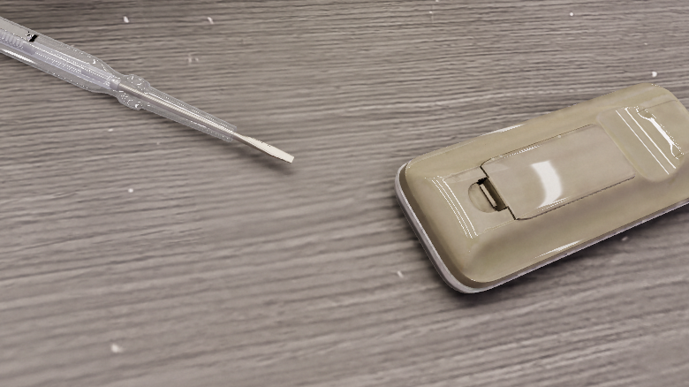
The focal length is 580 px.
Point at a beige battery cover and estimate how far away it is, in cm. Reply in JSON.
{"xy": [525, 192], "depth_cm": 19.4}
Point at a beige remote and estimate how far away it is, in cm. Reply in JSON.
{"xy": [458, 240], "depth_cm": 18.6}
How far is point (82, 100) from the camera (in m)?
0.216
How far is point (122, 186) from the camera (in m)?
0.200
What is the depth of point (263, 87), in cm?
23.1
